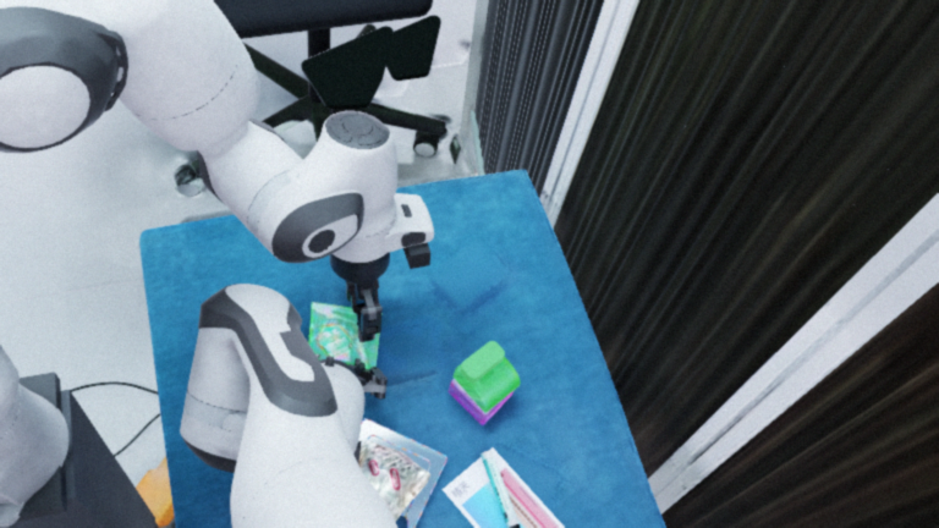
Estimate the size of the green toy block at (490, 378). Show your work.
Actual size ≈ 7.1 cm
Endpoints: (472, 355), (505, 397)
Size in the image = sqrt((505 - 472)^2 + (397 - 355)^2) = 53 px
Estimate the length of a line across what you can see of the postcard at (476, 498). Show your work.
Actual size ≈ 5.0 cm
Endpoints: (457, 506), (493, 492)
Size in the image = sqrt((493 - 457)^2 + (506 - 492)^2) = 39 px
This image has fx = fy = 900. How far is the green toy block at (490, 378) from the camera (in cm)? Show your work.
Distance from the camera = focal length * actual size / size in the image = 900 * 7.1 / 53 = 120.6 cm
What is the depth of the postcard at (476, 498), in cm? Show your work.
Distance from the camera = focal length * actual size / size in the image = 900 * 5.0 / 39 = 115.4 cm
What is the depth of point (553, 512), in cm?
114.7
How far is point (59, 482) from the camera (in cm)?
105.8
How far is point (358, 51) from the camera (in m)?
1.73
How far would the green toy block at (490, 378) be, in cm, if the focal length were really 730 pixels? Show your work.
Distance from the camera = focal length * actual size / size in the image = 730 * 7.1 / 53 = 97.8 cm
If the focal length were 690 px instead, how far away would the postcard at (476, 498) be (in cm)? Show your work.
Distance from the camera = focal length * actual size / size in the image = 690 * 5.0 / 39 = 88.5 cm
